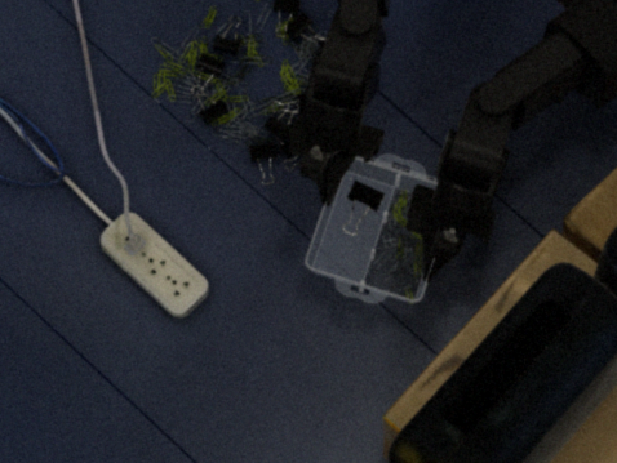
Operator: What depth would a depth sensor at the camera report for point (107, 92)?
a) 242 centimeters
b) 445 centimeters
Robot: b
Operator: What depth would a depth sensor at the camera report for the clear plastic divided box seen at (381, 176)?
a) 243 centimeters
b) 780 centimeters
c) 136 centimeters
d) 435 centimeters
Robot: d
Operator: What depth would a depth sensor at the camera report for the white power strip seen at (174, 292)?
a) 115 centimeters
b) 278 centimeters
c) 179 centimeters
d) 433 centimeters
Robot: d
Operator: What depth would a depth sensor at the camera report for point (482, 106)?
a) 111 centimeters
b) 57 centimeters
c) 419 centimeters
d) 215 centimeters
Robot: c
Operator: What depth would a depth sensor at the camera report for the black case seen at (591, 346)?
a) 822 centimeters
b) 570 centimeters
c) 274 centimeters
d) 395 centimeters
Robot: d
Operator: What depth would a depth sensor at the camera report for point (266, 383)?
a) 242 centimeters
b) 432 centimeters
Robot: b
